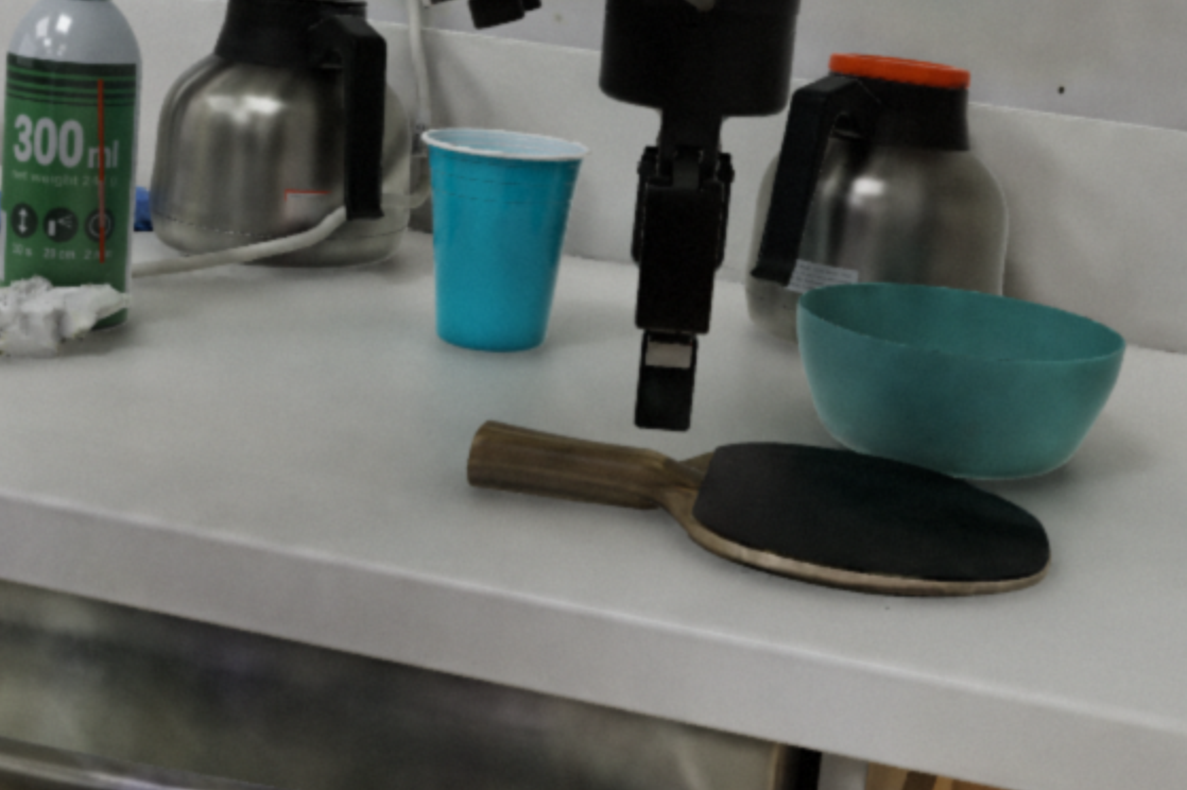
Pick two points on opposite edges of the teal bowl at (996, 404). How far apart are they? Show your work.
Physical size ≈ 15.2 cm
Edge pixels: (801, 356), (1103, 407)
Size in the image = √((1103 − 801)² + (407 − 356)²) = 306 px
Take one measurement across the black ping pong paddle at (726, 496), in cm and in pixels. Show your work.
Physical size ≈ 25.2 cm
Edge pixels: (471, 445), (1050, 561)
Size in the image = √((1050 − 471)² + (561 − 445)²) = 591 px
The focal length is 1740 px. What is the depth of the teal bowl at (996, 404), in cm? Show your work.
Distance from the camera = focal length × physical size ÷ size in the image = 1740 × 15.2 ÷ 306 = 86.4 cm
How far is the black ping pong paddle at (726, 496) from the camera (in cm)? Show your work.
Distance from the camera = focal length × physical size ÷ size in the image = 1740 × 25.2 ÷ 591 = 74.2 cm
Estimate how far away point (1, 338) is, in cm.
84.8
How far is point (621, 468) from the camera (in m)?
0.746
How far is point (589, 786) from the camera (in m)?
0.658
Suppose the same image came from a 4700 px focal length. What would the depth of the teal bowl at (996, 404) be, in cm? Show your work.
Distance from the camera = focal length × physical size ÷ size in the image = 4700 × 15.2 ÷ 306 = 233.5 cm
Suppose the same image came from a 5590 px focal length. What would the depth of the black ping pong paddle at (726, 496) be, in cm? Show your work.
Distance from the camera = focal length × physical size ÷ size in the image = 5590 × 25.2 ÷ 591 = 238.4 cm
